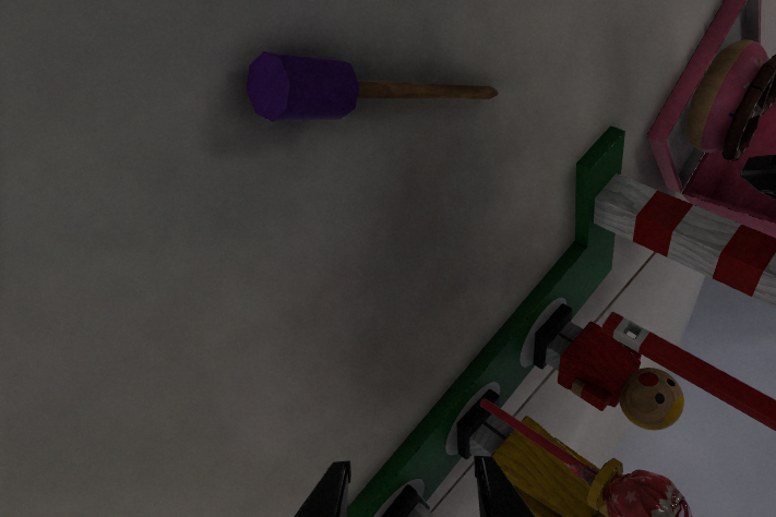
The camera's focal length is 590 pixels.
**Checking alignment with the red doll near column 572, row 347: does the arm go left or right?**
right

**Checking alignment with the red hanger near column 661, row 356: does the arm go left or right?**
right

**Checking alignment with the purple tipped stick near column 324, row 98: does the arm go left or right?**
left

**Checking alignment with the spot at pixel column 653, row 487: does the arm go left or right?**
right

**Checking alignment with the spot at pixel column 23, row 393: does the arm go left or right?**
left

**Checking alignment with the spot at pixel column 288, row 161: does the arm go left or right?**
left

